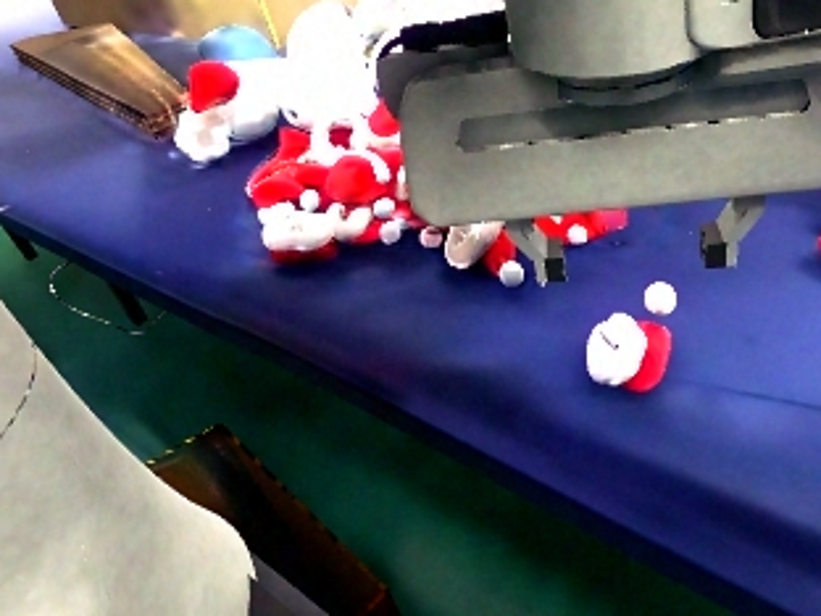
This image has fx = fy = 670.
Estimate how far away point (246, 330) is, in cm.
44.5
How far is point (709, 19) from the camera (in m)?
0.23
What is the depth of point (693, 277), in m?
0.41
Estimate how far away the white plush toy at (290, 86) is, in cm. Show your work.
Physical size ≈ 18.7 cm
Edges: (179, 119), (362, 65)
Apparent size = √((362 - 179)² + (119 - 65)²) = 191 px
Depth = focal length · physical size / apparent size = 670 · 18.7 / 191 = 65.6 cm
